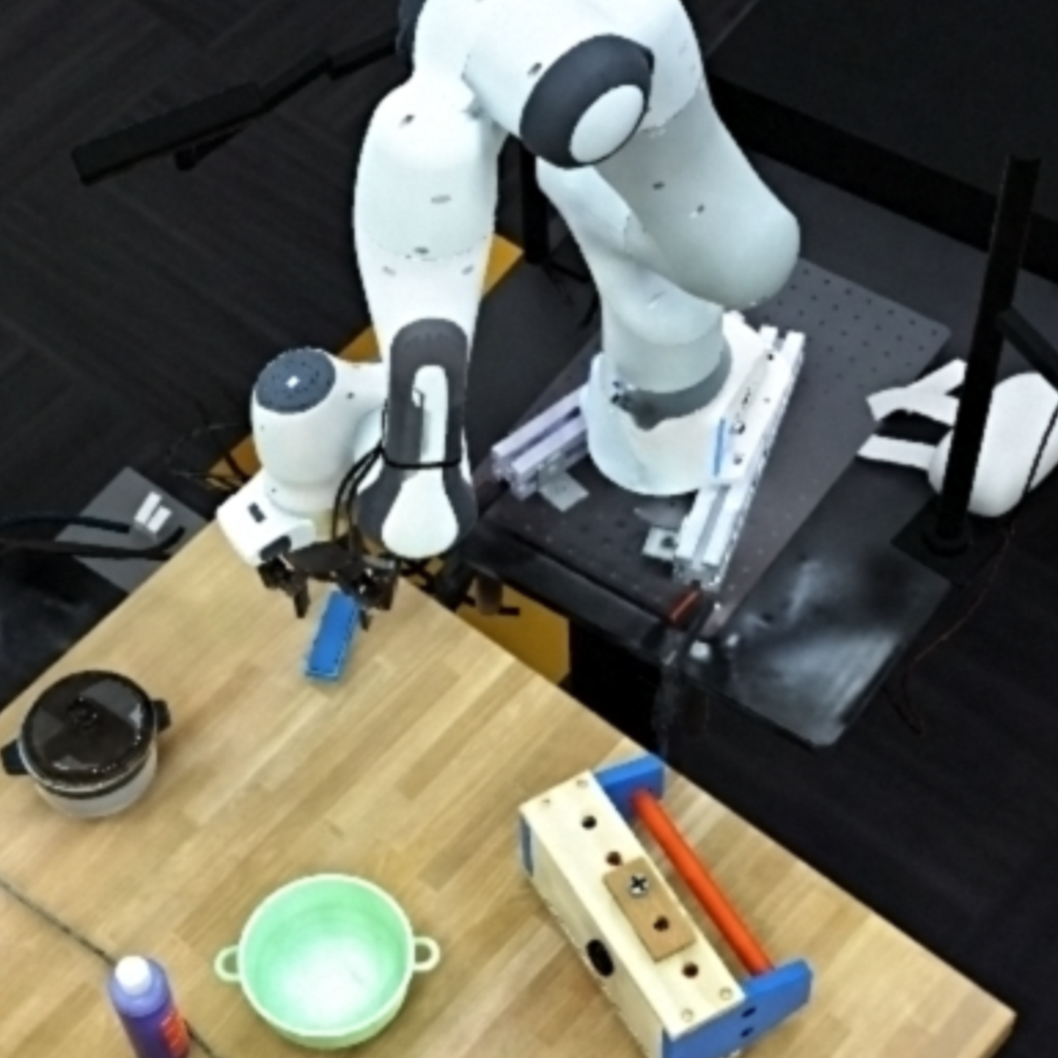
Am I right that the green dish is wider than 0.2 m? Reply YES or NO. -> NO
Depth reading at the blue block located at (336,625)? -> approx. 2.35 m
For my lab report, what is the width of the black pot lid located at (97,732)? -> approx. 0.12 m
Using depth, how far is the wooden toy located at (559,831) from the grey pot located at (114,798)? -> approx. 0.43 m
Report the point-to-point distance between the wooden block located at (649,916) and the blue block located at (336,625). -> approx. 0.49 m
